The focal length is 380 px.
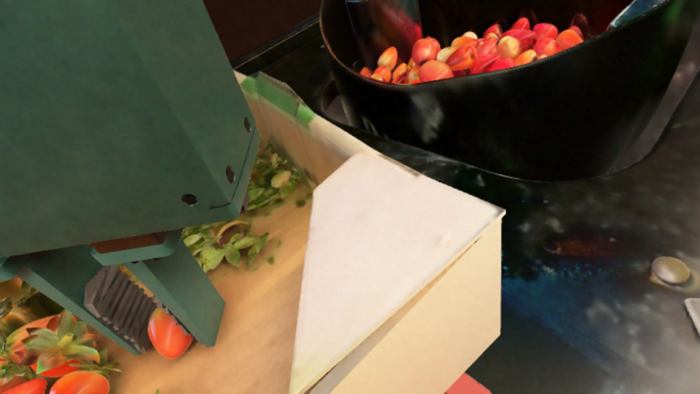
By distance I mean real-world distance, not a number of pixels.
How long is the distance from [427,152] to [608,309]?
0.500 feet

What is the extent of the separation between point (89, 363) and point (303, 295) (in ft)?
0.462

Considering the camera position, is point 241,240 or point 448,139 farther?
point 448,139

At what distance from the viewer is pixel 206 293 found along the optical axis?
0.183 metres

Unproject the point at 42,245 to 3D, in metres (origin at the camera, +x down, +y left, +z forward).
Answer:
(0.015, 0.096, 0.118)

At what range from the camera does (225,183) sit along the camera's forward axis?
4.18 inches

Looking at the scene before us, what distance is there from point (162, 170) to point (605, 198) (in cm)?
23.2

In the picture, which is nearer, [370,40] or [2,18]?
[2,18]

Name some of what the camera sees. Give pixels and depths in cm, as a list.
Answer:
- beige oval disc [670, 271]: 17.4 cm

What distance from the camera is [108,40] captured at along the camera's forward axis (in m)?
0.076

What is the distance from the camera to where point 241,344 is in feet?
0.620

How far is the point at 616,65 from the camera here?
219mm

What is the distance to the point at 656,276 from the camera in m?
0.181

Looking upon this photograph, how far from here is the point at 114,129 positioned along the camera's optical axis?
0.294 ft

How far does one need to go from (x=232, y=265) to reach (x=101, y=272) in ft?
0.232

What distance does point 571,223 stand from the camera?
21.2cm

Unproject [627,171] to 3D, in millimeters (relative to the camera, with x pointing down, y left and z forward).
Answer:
(-16, -169, 231)

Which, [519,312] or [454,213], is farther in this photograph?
[519,312]
